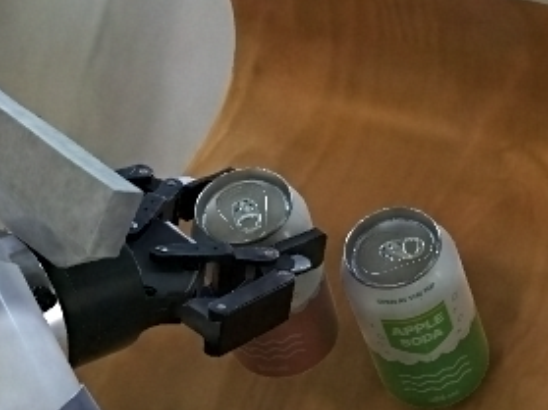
### Looking at this photo, what's the depth of the soda can @ (x=415, y=297)? Measure in metres. Number only.
1.040

### Let me know whether the point at (x=268, y=220) is farther from the camera than 0.8m. Reply YES or NO.
YES

### Determine whether the point at (x=527, y=267) is positioned at a distance of less than 2.8m from the camera. Reply YES or NO.
YES

### need distance the soda can @ (x=415, y=297) to the point at (x=521, y=393)
Measure in metres. Number only.
0.118

### The point at (x=266, y=220) and the point at (x=217, y=83): how much farther off is the second one? Measure in metres. Number only.
1.049

### Judging by depth only, is the point at (x=44, y=326) nearer to the viewer than the point at (x=509, y=171)? Reply YES or NO.
YES

### I want to know how far the point at (x=521, y=393) is from the camera. Measure in metres. Number only.
1.119

### Distance from the point at (x=509, y=171) to the point at (x=217, y=83)? Measure in metres. Number only.
0.920

